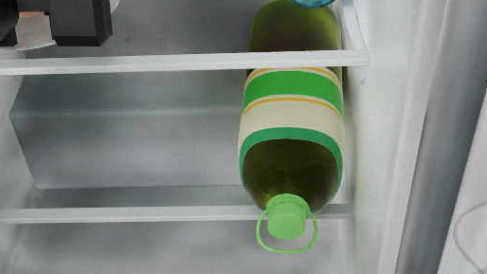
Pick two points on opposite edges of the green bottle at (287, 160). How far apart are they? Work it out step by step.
Actual size ~ 9.8 cm
Opposite edges: (238, 160), (344, 160)
Apparent size = 344 - 238 = 106 px
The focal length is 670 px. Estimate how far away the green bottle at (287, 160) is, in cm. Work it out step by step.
Distance = focal length * actual size / apparent size = 670 * 9.8 / 106 = 61.9 cm
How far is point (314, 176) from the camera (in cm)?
59.5
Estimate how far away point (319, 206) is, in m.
0.622
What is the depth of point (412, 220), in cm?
43.5
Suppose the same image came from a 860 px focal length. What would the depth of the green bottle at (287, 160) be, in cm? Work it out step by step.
Distance = focal length * actual size / apparent size = 860 * 9.8 / 106 = 79.5 cm
